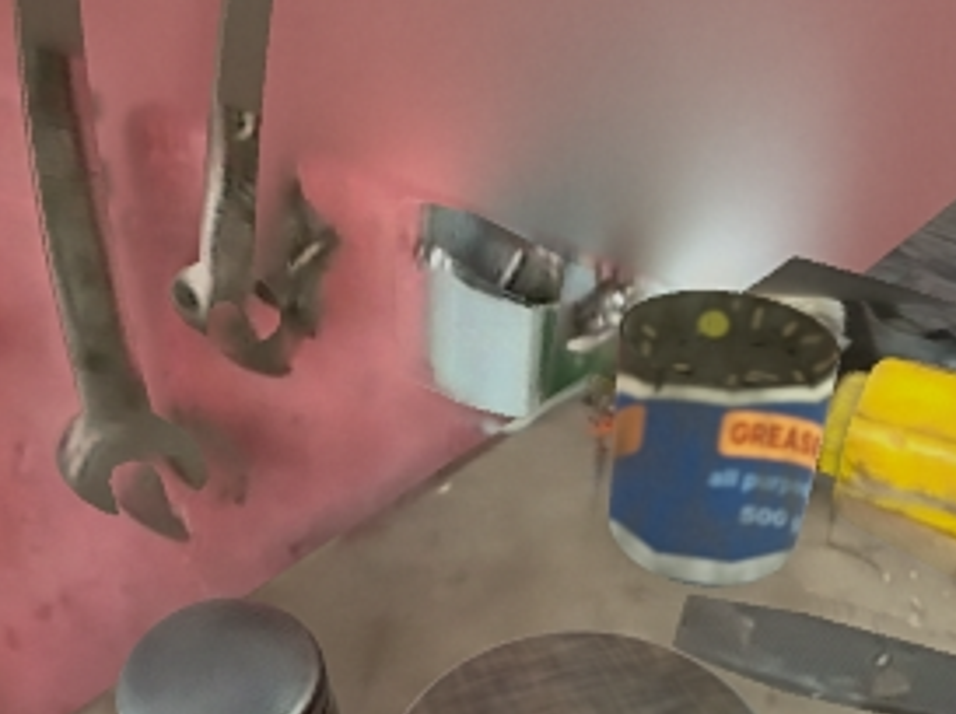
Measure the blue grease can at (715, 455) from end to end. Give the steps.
Physical span ~ 12.5 cm
Edges: (699, 583), (736, 291)
Apparent span = sqrt((736 - 699)**2 + (583 - 291)**2) = 294 px
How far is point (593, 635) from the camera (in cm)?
12.0
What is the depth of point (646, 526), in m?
0.31
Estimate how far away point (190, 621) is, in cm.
19.9
